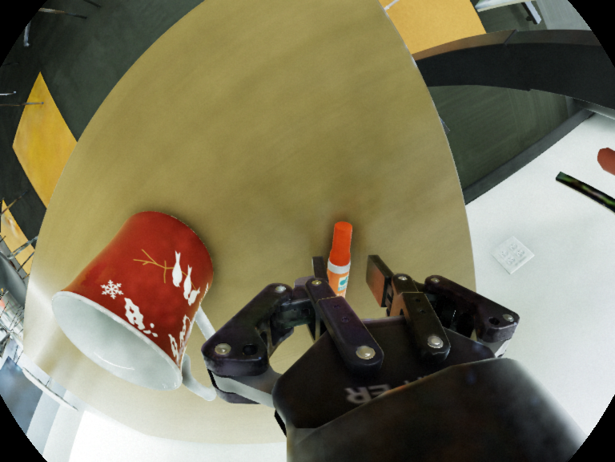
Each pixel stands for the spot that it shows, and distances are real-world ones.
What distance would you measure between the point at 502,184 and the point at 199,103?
3.852ft

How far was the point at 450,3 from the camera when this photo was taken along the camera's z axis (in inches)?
20.79

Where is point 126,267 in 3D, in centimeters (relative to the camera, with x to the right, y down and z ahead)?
(-9.8, 2.0, 10.3)

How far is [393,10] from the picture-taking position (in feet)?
1.889

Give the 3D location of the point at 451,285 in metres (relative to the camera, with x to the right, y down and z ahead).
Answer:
(0.077, 0.029, 0.111)

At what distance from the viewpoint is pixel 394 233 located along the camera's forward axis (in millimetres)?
174

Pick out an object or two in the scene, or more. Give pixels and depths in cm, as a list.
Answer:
- red mug (152, 314): 9.9 cm

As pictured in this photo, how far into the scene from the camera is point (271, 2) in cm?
9.3

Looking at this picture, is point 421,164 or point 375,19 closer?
point 375,19

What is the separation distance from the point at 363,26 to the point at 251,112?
0.087 m

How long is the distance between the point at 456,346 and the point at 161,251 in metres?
0.160

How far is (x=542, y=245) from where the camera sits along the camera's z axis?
1.695 feet

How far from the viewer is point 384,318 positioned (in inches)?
3.74

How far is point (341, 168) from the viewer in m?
0.147

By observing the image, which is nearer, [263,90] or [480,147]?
[263,90]

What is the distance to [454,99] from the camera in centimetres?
74.8

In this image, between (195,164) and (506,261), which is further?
(506,261)
